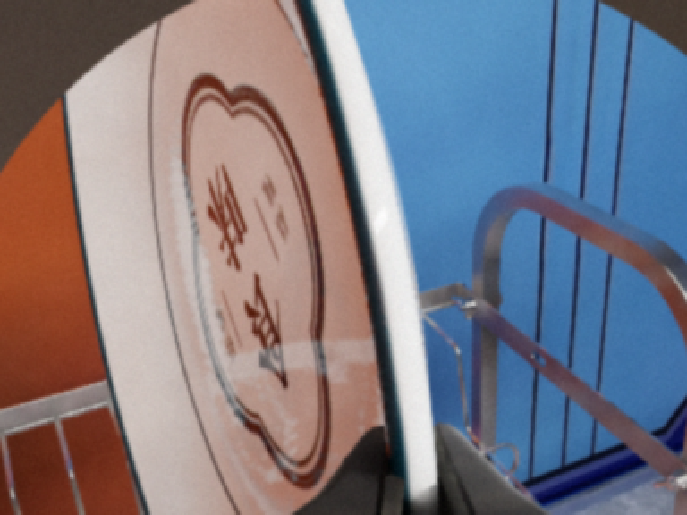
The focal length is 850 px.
From where the picture was taken, the silver dish rack at 686,295 is about 31.2 cm away.
The estimated depth of the point at 169,124 from the camera is 21.2 cm.
The camera depth at the point at 297,344 is 15.9 cm.
The 3D distance between the point at 297,344 and the silver dish rack at 686,295 comes to 20.5 cm.
Of the point at 666,236 and the point at 288,245, the more remote from the camera is the point at 666,236.
Measured from the camera, the point at 29,38 is 1.7 cm away.
The image puts the point at 40,160 at a depth of 49.9 cm.
From the point at 288,245 to the point at 666,236 it is 65.6 cm.
